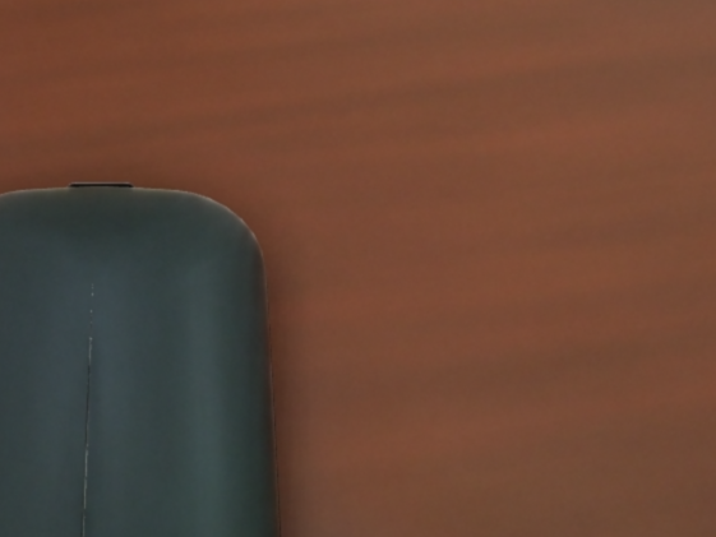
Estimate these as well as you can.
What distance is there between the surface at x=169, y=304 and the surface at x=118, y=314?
6 mm
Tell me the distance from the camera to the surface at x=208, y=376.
145 mm
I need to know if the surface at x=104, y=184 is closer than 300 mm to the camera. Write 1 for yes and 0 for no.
1
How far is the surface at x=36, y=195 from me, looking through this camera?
159 mm
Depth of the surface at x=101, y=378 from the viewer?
141 mm
